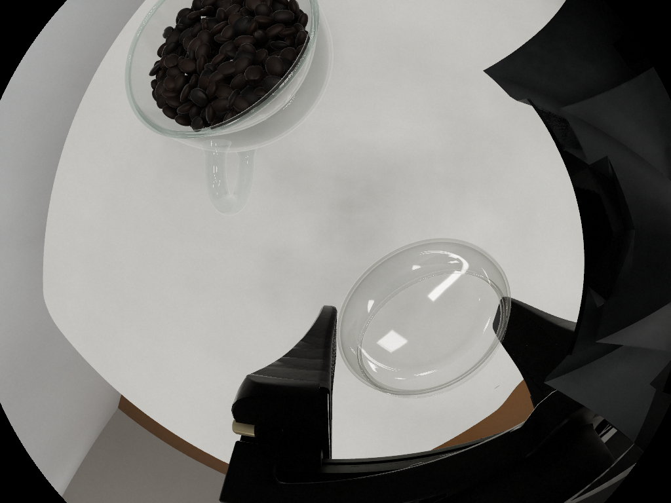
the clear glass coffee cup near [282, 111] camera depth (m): 0.088
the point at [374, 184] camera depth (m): 0.158
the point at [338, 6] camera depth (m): 0.115
